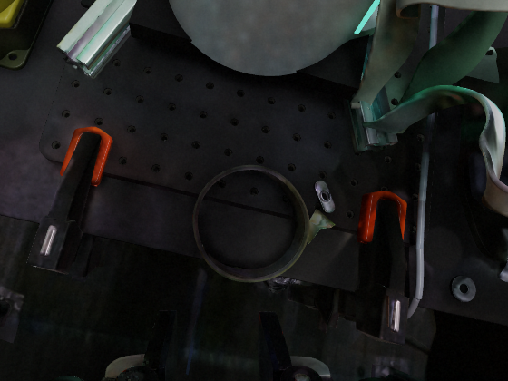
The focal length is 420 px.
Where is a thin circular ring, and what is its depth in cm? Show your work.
Pixel: (279, 267)
Edges: (208, 181), (292, 265)
Size in the image = √((292 − 208)² + (265 − 181)²) = 119 px
Physical size ≈ 8.3 cm
Depth = focal length × physical size ÷ size in the image = 420 × 8.3 ÷ 119 = 29.3 cm
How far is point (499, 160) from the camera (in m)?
0.228
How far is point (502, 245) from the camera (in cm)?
33.2
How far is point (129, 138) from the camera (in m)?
0.317
